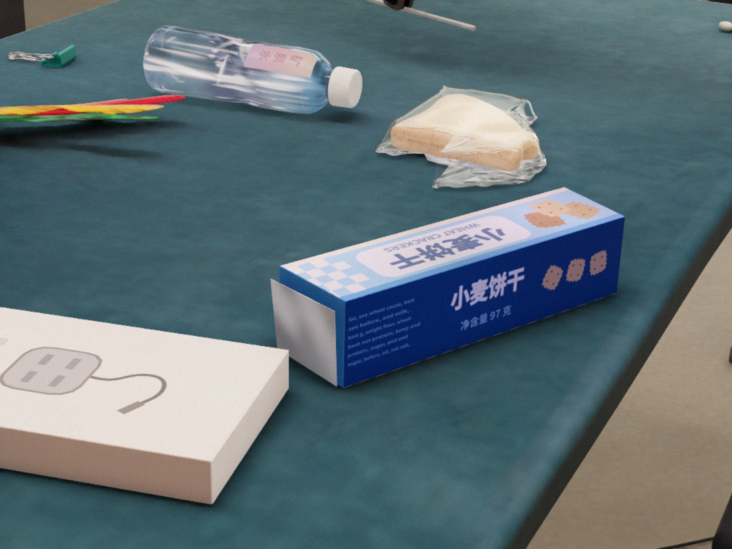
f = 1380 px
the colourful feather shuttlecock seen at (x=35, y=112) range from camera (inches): 39.9
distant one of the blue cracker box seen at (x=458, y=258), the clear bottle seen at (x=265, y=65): clear bottle
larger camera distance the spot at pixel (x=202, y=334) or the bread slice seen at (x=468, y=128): bread slice seen at (x=468, y=128)
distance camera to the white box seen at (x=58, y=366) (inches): 26.4
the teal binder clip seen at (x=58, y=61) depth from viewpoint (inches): 49.0
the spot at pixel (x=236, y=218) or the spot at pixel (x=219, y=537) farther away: spot at pixel (x=236, y=218)
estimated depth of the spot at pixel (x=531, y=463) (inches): 25.4
